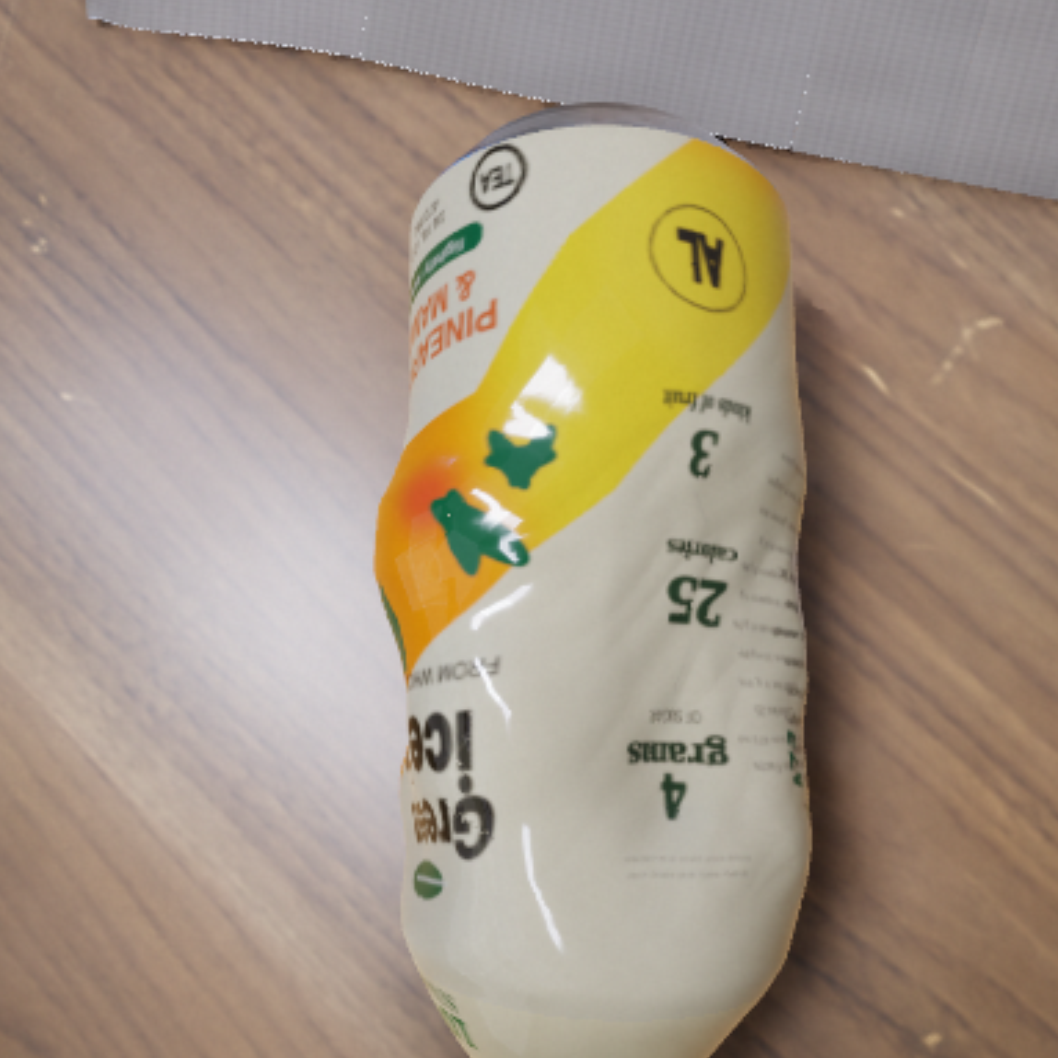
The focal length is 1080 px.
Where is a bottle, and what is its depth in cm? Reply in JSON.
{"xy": [617, 567], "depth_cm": 15.5}
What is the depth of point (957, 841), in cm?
21.3
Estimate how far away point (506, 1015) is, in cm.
15.6
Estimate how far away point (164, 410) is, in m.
0.226
